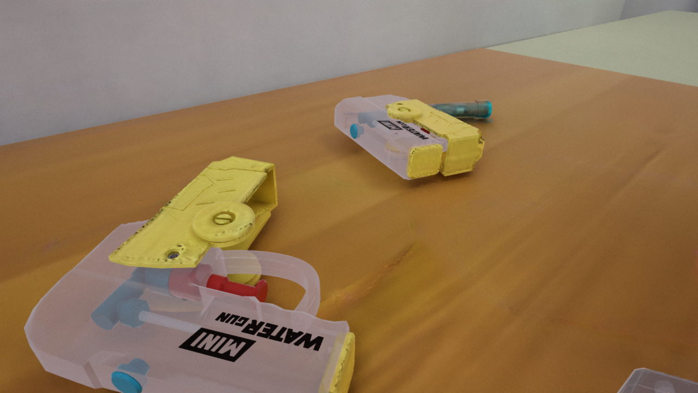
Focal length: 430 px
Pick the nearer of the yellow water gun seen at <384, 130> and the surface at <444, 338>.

The nearer one is the surface at <444, 338>.

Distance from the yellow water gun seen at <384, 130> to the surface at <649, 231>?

Around 14.0 centimetres, point to point.

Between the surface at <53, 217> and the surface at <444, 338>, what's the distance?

They're about 18.2 centimetres apart.

